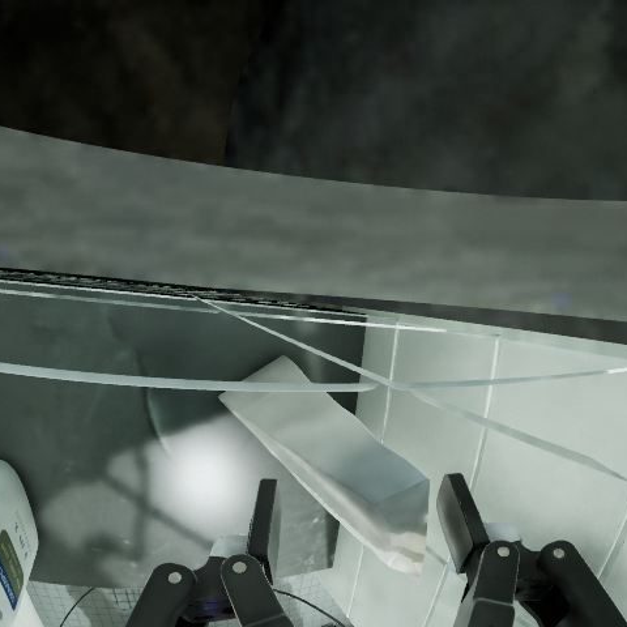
The lateral correction needed for the surface at <530, 82> is to the right.
With the gripper as reference, the surface at <529, 103> sits to the right.
Seen from the camera, the surface at <308, 536> lies at a depth of 234mm.
Counting only the direction the gripper points, the surface at <530, 82> is ahead of the jaw tips by 48mm.
